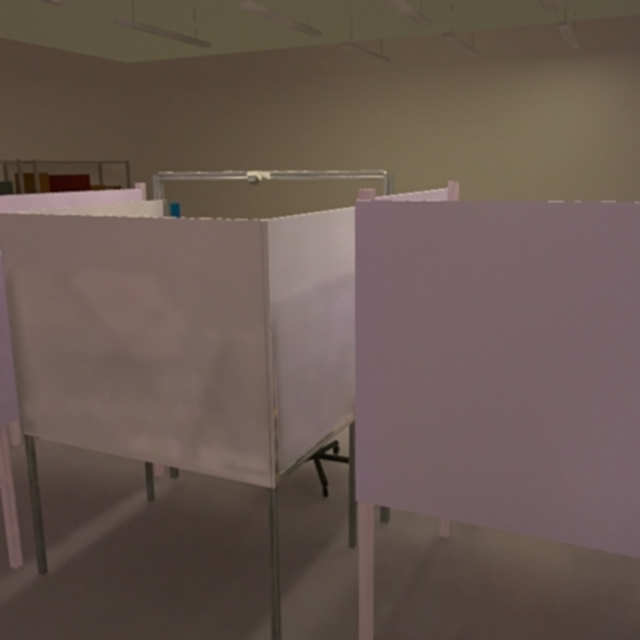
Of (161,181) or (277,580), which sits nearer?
(277,580)

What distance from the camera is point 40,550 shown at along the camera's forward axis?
3.07 m

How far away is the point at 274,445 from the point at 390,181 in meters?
1.38

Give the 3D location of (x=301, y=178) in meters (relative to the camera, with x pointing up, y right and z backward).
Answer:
(0.685, -0.090, -3.335)

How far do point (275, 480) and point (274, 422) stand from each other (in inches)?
8.55

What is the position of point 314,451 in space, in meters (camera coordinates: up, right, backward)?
(-0.523, -0.022, -2.740)

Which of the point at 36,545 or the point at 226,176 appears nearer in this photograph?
the point at 36,545

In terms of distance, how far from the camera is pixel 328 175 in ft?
10.78

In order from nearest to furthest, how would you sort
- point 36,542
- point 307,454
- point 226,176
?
1. point 307,454
2. point 36,542
3. point 226,176

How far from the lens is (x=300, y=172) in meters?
3.33

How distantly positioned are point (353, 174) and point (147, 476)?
1.97m

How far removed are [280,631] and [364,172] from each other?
1987 mm

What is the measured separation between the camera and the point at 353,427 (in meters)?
3.16

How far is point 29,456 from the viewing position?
298.1cm

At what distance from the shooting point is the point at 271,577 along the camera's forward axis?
8.367 feet

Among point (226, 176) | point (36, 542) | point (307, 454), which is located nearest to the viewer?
point (307, 454)

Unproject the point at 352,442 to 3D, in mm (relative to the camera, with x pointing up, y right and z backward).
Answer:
(-567, 150, -3185)

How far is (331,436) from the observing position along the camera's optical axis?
9.468 ft

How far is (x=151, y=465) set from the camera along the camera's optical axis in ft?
12.32

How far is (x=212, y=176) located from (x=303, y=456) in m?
1.63

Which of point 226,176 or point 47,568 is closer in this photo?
point 47,568

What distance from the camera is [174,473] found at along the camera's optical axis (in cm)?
404.7

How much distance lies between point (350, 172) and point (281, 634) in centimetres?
200.3
